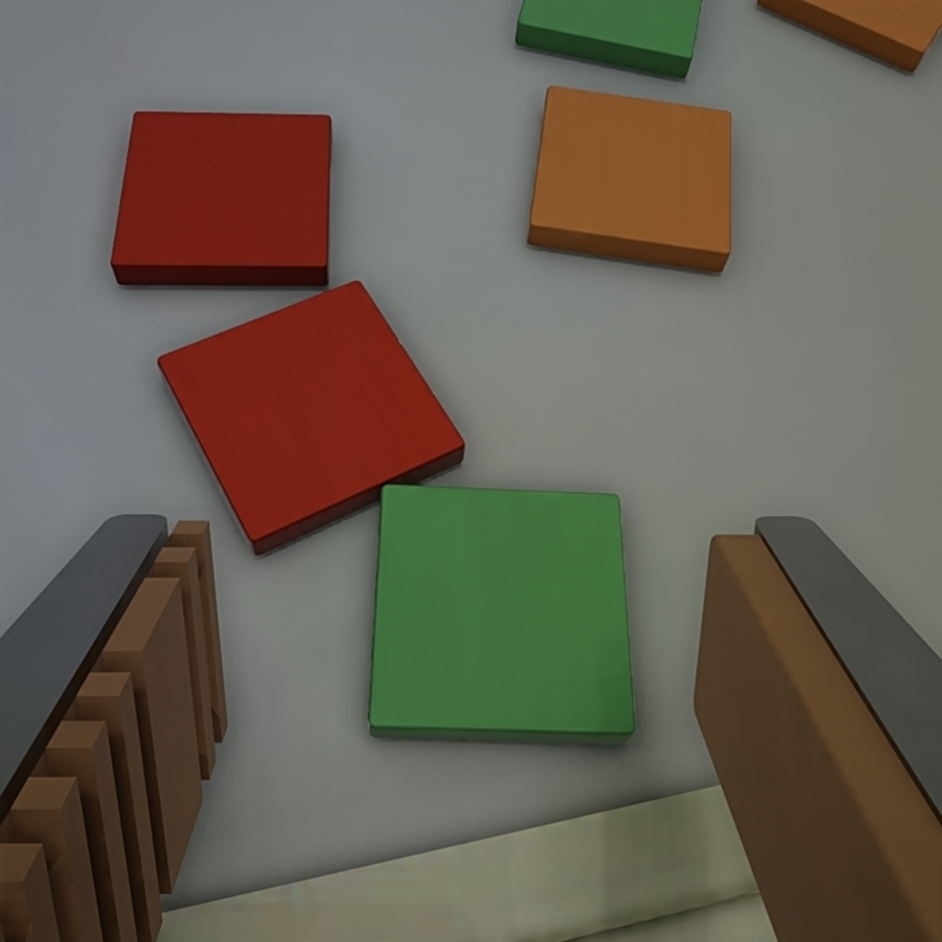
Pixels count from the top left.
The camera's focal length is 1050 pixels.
1. How wide should I open the fingers to get around the green square tile seen at (468, 612)?
1.0 inches or so.
2. Does the red square tile seen at (314, 375) fit in 2 inches of space side to side? (Y/N)
Y
3. will need to grip the orange square tile seen at (606, 199), how wide is it
Somewhere near 1.0 inches.
4. Which is the closer of the two, the orange square tile seen at (606, 199) or the green square tile seen at (468, 612)?
It's the green square tile.
